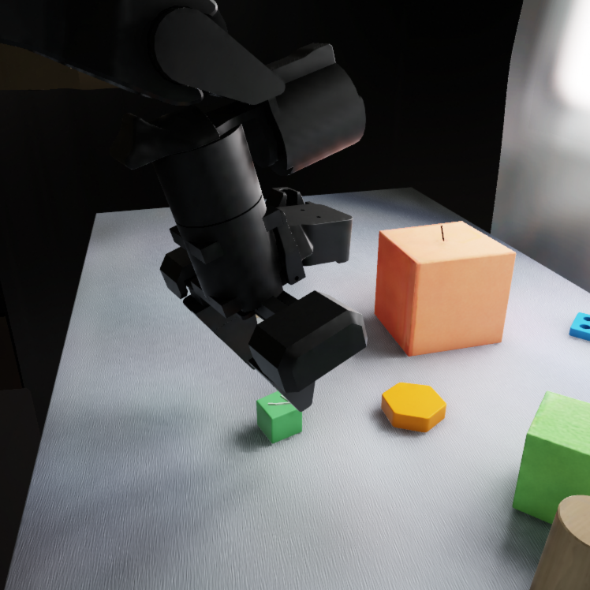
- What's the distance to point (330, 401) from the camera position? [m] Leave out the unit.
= 0.502
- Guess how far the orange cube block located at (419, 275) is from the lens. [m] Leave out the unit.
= 0.532
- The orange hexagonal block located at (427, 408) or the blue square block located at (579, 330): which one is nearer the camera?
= orange hexagonal block
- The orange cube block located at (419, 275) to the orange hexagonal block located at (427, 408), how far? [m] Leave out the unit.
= 0.125
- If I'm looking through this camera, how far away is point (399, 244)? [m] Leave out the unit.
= 0.572
